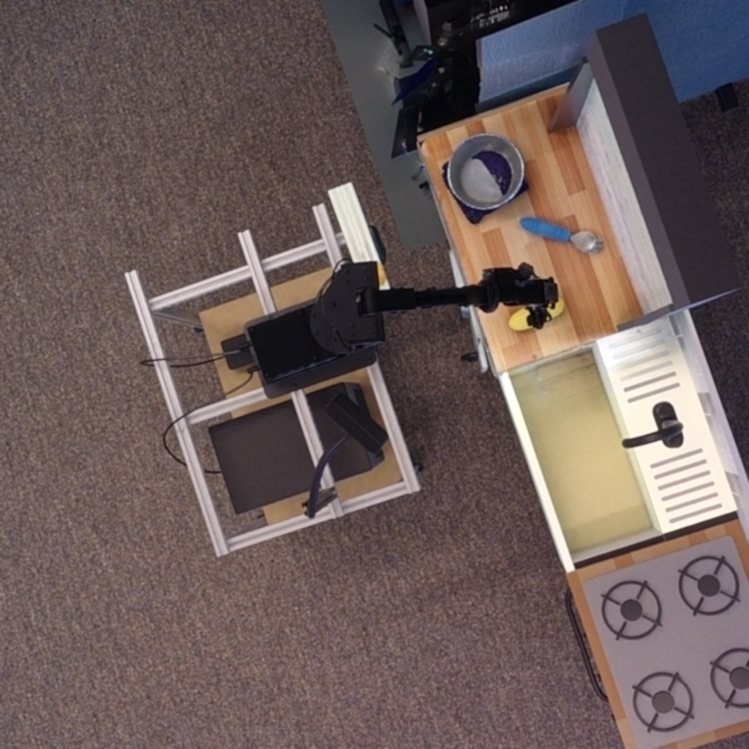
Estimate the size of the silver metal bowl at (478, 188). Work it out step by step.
Real span: about 11.7 cm
Opposite edges: (447, 171), (524, 171)
Apparent span = 524 - 447 = 77 px
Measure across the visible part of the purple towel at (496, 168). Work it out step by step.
Real span: about 6.8 cm
Opposite edges: (482, 151), (510, 184)
Apparent span = sqrt((510 - 482)^2 + (184 - 151)^2) = 43 px
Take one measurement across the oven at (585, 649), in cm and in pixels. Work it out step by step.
Real span: about 18.9 cm
Opposite edges: (566, 592), (602, 700)
Apparent span = sqrt((602 - 566)^2 + (700 - 592)^2) = 114 px
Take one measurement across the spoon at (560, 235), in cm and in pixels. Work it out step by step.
Real span: about 13.1 cm
Opposite edges: (520, 224), (601, 246)
Apparent span = sqrt((601 - 520)^2 + (246 - 224)^2) = 84 px
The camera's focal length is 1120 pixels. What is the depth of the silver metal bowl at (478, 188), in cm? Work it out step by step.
Depth = focal length * real span / apparent span = 1120 * 11.7 / 77 = 170.2 cm
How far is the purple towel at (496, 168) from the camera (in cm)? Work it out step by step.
Depth = focal length * real span / apparent span = 1120 * 6.8 / 43 = 177.1 cm
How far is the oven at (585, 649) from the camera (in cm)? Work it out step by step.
Depth = focal length * real span / apparent span = 1120 * 18.9 / 114 = 185.7 cm
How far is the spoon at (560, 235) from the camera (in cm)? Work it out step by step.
Depth = focal length * real span / apparent span = 1120 * 13.1 / 84 = 174.7 cm
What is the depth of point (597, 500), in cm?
183.9
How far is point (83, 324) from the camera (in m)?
2.366
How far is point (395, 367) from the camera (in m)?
2.305
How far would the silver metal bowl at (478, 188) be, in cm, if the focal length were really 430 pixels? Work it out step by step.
Depth = focal length * real span / apparent span = 430 * 11.7 / 77 = 65.3 cm
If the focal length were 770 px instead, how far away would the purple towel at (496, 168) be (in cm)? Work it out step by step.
Depth = focal length * real span / apparent span = 770 * 6.8 / 43 = 121.8 cm
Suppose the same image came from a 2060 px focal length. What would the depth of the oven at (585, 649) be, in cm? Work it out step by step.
Depth = focal length * real span / apparent span = 2060 * 18.9 / 114 = 341.5 cm
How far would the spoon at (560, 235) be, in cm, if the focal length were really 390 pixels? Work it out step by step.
Depth = focal length * real span / apparent span = 390 * 13.1 / 84 = 60.8 cm
